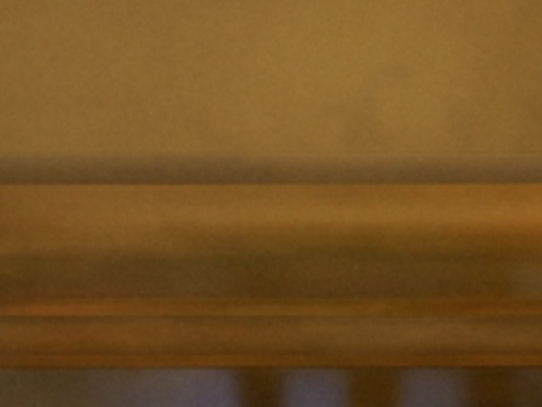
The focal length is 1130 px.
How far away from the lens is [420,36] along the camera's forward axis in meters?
0.262

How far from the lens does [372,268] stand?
11.4 centimetres

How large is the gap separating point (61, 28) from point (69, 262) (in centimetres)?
16.4

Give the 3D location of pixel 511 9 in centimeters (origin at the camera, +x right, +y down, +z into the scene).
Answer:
(5.6, -4.5, 26.2)

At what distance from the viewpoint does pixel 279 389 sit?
0.448ft

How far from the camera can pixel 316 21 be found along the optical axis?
0.870 feet

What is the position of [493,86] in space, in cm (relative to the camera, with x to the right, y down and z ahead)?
(5.0, -2.7, 25.6)

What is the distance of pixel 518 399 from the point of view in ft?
0.458

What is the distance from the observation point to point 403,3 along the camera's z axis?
26.5cm

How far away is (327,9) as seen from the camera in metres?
0.266

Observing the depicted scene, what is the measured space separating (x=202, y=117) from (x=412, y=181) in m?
0.140

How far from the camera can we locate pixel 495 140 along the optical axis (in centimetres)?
25.1

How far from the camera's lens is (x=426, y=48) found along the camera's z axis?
0.854 ft

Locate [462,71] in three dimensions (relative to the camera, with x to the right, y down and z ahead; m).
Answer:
(0.044, -0.030, 0.258)
